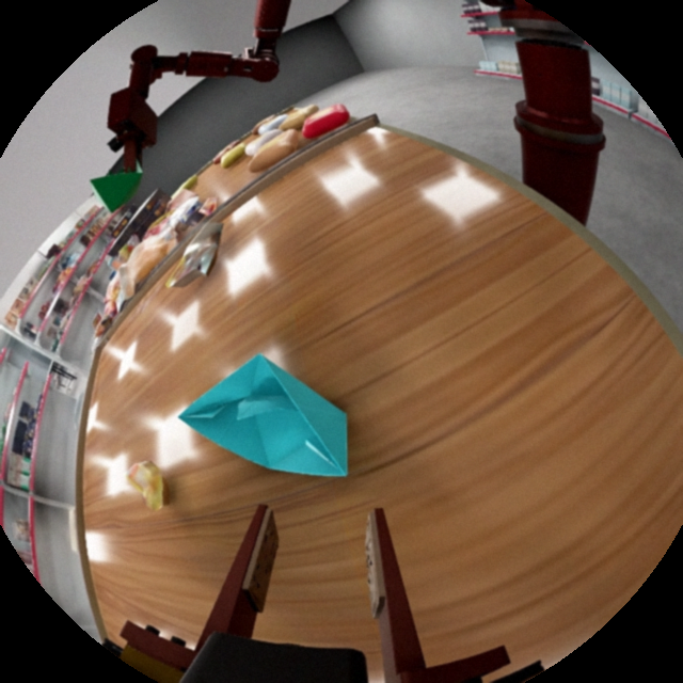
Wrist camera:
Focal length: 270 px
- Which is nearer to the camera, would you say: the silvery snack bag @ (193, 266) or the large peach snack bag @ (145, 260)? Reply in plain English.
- It's the silvery snack bag.
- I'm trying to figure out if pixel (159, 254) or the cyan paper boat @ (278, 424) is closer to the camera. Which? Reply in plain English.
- I'd say the cyan paper boat @ (278, 424).
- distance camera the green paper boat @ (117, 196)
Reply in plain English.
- Maybe 9.8 inches.
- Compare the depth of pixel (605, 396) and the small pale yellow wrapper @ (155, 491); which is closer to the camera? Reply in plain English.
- Pretty sure it's pixel (605, 396).
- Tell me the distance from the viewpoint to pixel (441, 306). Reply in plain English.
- 8.4 inches from the camera.
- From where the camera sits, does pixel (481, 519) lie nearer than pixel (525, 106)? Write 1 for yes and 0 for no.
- 1
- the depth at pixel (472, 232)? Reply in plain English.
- The camera is 9.1 inches from pixel (472, 232).
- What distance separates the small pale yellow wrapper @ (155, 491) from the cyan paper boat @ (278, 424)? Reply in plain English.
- Just about 7.2 inches.
